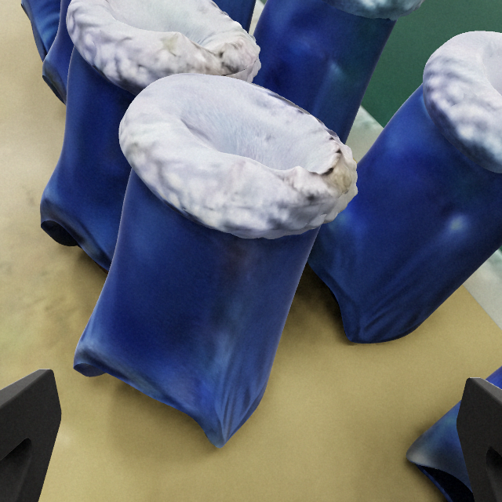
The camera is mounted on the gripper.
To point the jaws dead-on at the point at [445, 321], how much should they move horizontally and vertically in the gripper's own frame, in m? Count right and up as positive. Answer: [0.115, -0.103]
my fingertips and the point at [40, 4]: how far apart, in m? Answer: 0.400
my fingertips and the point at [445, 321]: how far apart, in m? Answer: 0.238
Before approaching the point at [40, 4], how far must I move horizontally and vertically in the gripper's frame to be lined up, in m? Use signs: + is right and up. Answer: [-0.172, 0.070]
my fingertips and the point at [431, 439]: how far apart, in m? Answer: 0.163
